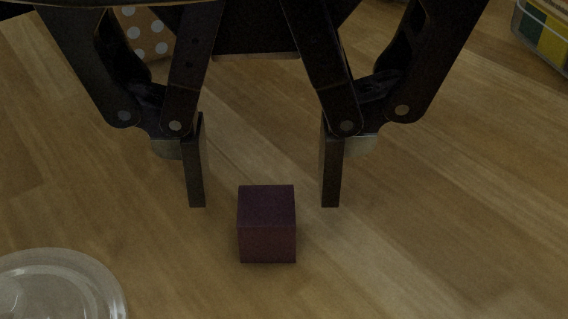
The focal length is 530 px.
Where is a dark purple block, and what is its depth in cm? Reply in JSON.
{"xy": [266, 239], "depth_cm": 22.8}
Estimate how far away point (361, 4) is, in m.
0.422
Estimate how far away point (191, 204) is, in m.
0.221
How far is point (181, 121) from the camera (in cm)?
19.1
